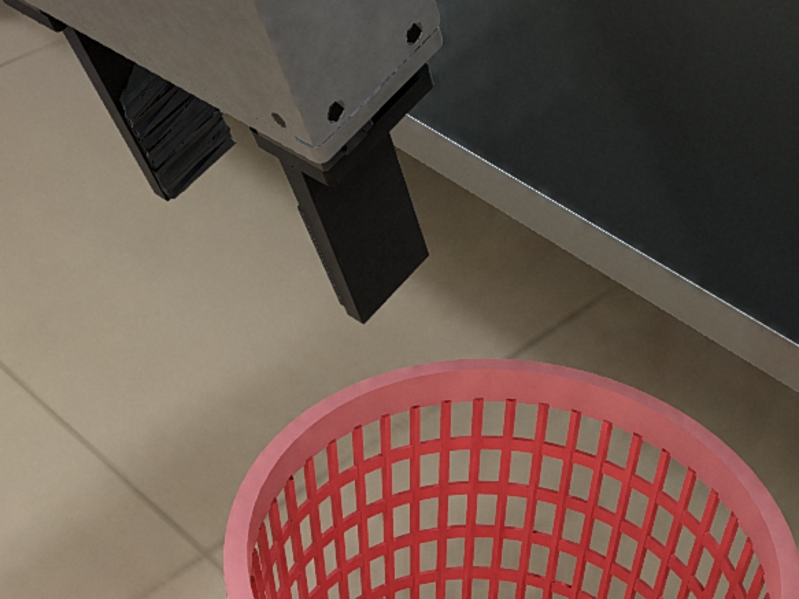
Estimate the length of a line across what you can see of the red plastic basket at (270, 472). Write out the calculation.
Physical span ≈ 22.8 cm
Opposite edges: (244, 478), (759, 478)
Apparent span = 759 - 244 = 515 px
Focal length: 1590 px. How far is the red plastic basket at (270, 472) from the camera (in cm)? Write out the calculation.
Depth = focal length × physical span / apparent span = 1590 × 22.8 / 515 = 70.4 cm
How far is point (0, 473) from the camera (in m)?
1.077
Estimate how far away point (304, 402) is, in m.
1.126
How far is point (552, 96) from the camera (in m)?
1.045
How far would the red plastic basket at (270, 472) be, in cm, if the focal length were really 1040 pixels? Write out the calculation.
Depth = focal length × physical span / apparent span = 1040 × 22.8 / 515 = 46.0 cm
